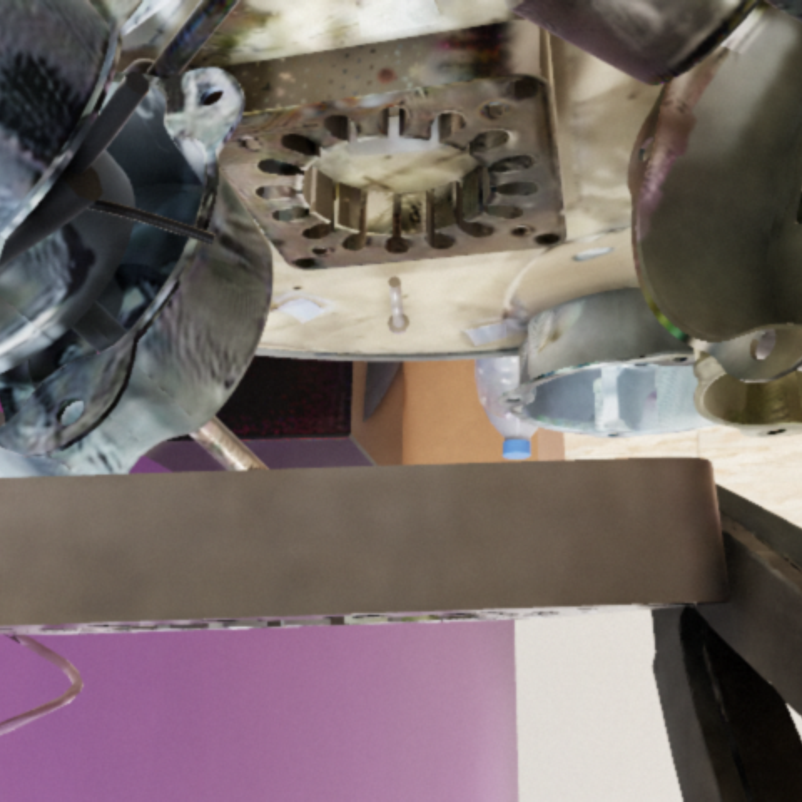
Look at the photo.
Only counting the approach direction, the brown square stator plate @ (x=522, y=162) is forward of the fingertip plane by 0.127 m.
Seen from the wrist camera, the brown square stator plate @ (x=522, y=162) is offset from the fingertips by 0.050 m right.
